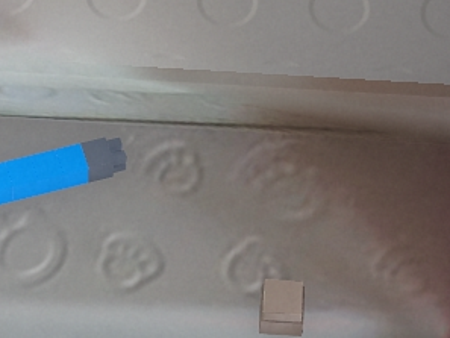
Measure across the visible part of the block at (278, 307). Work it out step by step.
Real size ≈ 2.1 cm
Endpoints: (260, 306), (304, 309)
Apparent size = sqrt((304 - 260)^2 + (309 - 306)^2) = 44 px
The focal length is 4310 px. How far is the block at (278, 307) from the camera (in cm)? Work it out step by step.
Distance from the camera = focal length * real size / apparent size = 4310 * 2.1 / 44 = 205.7 cm
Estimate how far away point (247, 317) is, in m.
2.11
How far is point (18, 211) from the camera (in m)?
2.14
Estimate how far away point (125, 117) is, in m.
2.15
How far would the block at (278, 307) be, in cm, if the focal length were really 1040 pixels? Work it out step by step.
Distance from the camera = focal length * real size / apparent size = 1040 * 2.1 / 44 = 49.6 cm
